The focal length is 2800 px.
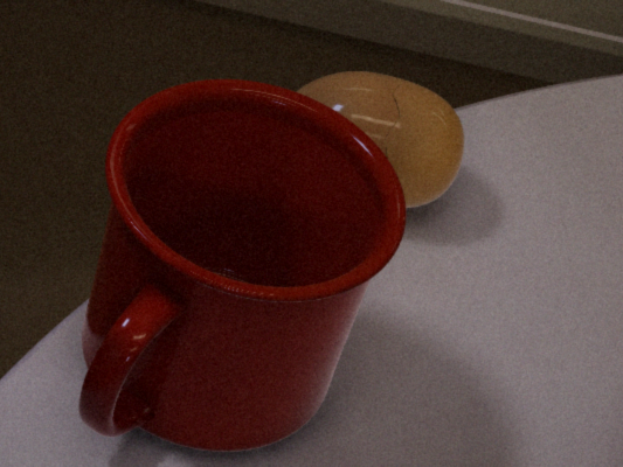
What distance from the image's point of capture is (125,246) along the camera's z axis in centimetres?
82.5

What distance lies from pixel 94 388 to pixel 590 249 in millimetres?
226

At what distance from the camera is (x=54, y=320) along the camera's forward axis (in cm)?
189.5

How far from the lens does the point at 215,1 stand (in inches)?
84.96

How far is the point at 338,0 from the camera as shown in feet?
7.04

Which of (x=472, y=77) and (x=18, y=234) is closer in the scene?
(x=18, y=234)

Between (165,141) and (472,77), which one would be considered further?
(472,77)

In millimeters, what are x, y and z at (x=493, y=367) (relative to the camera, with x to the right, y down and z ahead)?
(60, 44, 917)

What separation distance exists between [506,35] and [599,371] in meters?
1.25

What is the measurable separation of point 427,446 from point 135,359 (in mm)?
122

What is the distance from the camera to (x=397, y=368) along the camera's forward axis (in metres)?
0.91

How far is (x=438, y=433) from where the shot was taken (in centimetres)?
89.1

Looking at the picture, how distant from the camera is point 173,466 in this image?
85.7cm

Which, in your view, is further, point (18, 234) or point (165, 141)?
point (18, 234)

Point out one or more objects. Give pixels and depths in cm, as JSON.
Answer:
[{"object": "red mug", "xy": [261, 313], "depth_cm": 81.4}]

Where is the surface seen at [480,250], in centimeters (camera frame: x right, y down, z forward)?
(5.8, 0.6, 95.5)

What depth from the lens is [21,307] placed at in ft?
6.22

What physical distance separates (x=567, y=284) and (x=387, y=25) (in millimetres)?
1220
